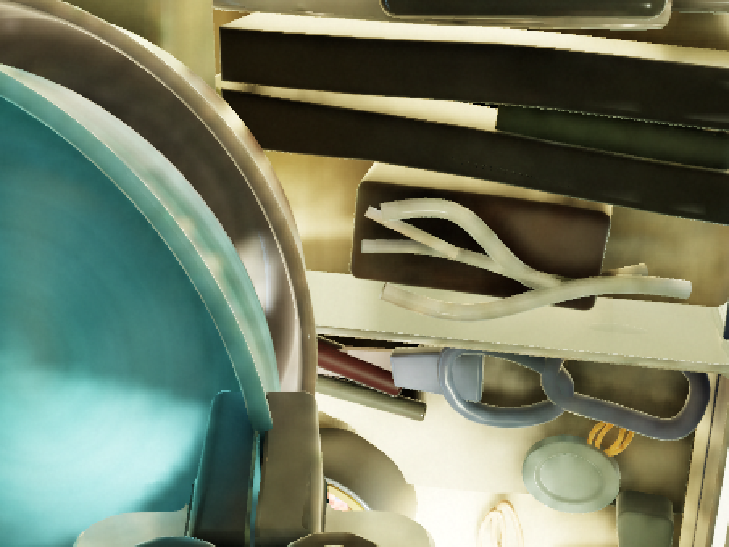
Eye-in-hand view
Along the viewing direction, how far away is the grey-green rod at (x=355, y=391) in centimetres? 43.0cm or so.
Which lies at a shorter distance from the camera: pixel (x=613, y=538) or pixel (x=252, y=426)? Pixel (x=252, y=426), it seems.
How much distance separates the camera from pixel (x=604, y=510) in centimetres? 44.6cm, roughly.
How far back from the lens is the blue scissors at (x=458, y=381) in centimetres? Approximately 41.6cm.
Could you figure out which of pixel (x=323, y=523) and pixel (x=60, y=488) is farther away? Pixel (x=60, y=488).
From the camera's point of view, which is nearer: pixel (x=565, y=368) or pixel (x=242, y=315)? Pixel (x=242, y=315) sits closer.
